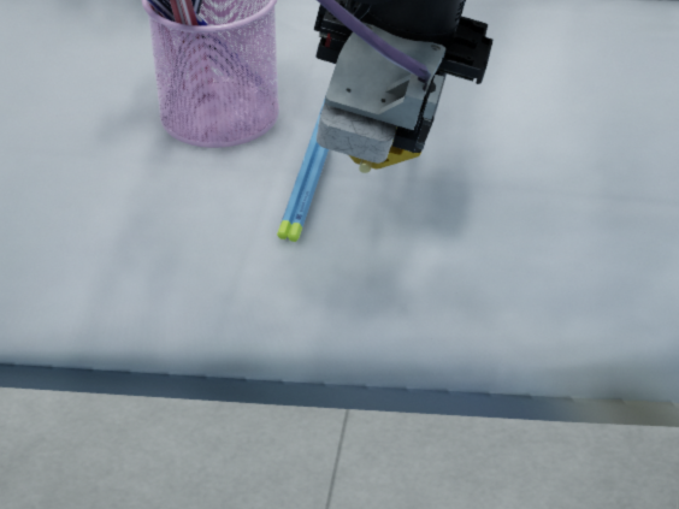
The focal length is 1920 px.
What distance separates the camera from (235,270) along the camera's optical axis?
1.159m

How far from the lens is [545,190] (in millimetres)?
1214

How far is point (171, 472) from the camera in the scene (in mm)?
2069

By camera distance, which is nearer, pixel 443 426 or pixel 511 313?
pixel 511 313

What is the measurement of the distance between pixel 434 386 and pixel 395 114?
0.510 feet

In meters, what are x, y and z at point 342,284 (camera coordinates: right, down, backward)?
(0.002, 0.018, -1.146)

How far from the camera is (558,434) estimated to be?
6.885ft

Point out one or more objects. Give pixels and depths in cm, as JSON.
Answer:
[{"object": "pink mesh pen holder", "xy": [223, 122], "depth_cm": 124.5}, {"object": "light blue pencil", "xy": [316, 164], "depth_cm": 123.1}]

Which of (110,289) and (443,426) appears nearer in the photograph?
(110,289)

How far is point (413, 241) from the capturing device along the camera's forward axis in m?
1.177

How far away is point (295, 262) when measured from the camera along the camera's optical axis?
3.817ft

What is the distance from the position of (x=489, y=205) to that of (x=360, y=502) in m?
0.877

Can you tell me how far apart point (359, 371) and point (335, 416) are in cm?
105.1

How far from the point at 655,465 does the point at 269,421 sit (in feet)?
1.392

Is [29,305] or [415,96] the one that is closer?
[415,96]

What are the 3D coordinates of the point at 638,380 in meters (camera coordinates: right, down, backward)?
(0.167, 0.071, -1.073)

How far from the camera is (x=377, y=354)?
1.096m

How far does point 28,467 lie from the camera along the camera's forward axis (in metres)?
2.080
